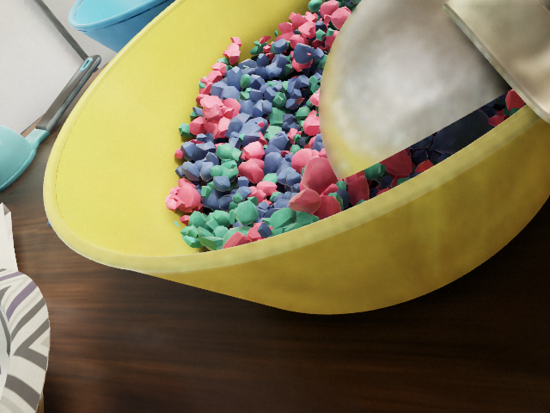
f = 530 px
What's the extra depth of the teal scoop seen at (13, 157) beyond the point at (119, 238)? 21.1 centimeters
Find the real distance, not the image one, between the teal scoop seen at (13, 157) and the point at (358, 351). 29.9 centimeters
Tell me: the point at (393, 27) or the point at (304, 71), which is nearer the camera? the point at (393, 27)
